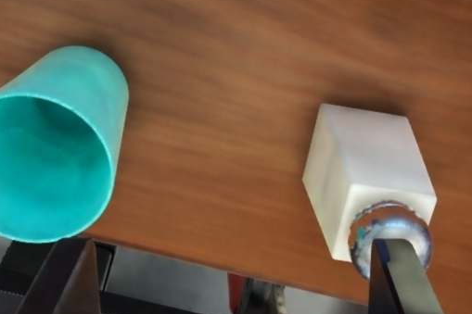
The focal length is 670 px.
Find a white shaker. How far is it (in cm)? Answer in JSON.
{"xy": [353, 206], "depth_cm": 20.9}
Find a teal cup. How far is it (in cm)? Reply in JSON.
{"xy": [72, 96], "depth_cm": 19.4}
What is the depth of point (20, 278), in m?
0.35
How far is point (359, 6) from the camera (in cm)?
24.8
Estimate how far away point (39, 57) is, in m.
0.25
